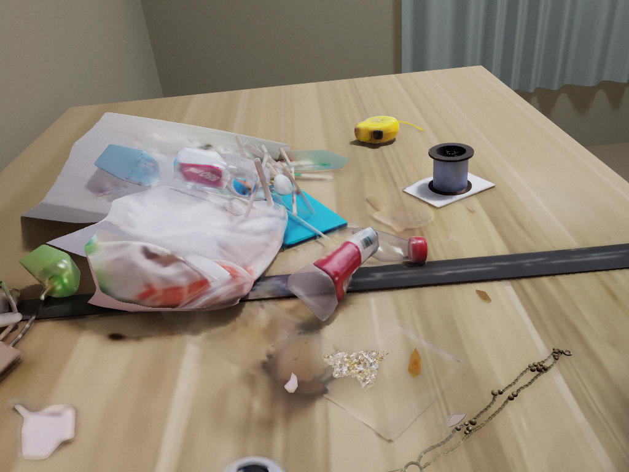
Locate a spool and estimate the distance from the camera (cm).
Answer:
(450,184), 83.1 cm

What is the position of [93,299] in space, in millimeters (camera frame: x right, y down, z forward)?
(-274, 79, 661)

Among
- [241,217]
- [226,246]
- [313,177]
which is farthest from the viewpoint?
[313,177]

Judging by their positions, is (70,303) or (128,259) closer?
(128,259)

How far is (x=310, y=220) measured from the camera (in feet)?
2.594

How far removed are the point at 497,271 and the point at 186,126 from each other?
699 mm

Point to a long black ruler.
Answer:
(387,281)

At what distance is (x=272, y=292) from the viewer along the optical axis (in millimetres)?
662

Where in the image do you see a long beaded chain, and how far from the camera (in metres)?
[468,431], 0.470 metres

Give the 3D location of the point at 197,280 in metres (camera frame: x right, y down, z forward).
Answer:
(-0.132, 0.050, 0.601)

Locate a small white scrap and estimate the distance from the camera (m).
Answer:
[39, 431], 0.510 m

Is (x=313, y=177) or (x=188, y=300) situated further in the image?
(x=313, y=177)

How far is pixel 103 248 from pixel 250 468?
0.316 m

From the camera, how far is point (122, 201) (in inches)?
26.63

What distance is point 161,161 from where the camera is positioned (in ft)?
2.859

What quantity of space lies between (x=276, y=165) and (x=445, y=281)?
11.90 inches

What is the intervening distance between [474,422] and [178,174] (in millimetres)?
497

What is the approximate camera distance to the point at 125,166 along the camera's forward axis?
796mm

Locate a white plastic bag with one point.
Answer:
[137,217]

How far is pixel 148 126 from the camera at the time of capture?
1.046 m

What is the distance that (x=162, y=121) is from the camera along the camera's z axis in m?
1.097

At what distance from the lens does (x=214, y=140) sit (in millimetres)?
1017
